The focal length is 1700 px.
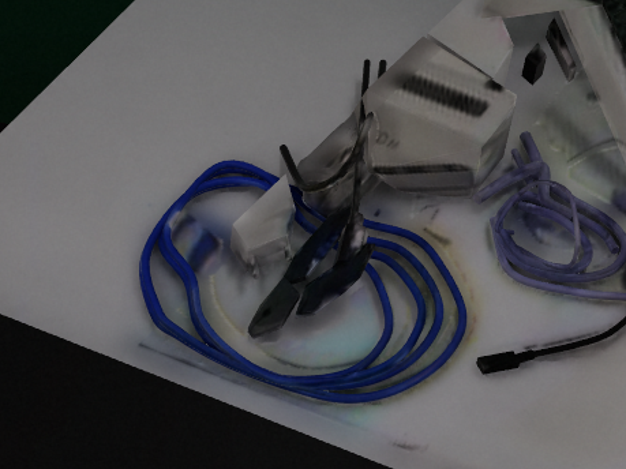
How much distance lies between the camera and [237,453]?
1060 millimetres

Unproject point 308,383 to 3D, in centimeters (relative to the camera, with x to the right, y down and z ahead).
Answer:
(-0.3, 9.9, 112.7)

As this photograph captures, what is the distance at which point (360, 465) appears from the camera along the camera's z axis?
3.490ft

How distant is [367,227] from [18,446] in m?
0.35

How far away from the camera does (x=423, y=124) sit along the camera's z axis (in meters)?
1.31

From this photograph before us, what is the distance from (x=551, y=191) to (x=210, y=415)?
15.21 inches

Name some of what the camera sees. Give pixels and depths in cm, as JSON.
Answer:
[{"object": "black clamp", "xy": [277, 299], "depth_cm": 117.6}, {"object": "purple cable coil", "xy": [521, 172], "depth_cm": 133.1}, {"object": "blue cable coil", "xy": [216, 349], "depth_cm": 115.0}, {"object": "white plug", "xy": [251, 232], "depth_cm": 122.6}]

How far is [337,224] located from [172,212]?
0.12 meters

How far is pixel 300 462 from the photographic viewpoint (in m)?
1.06

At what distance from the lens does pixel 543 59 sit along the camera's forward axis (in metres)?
1.45

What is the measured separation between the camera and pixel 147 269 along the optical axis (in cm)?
119.9

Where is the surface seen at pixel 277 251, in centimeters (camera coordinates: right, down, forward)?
(-2.6, 1.2, 123.3)

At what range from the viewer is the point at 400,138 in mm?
1299

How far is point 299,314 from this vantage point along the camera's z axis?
1167 millimetres
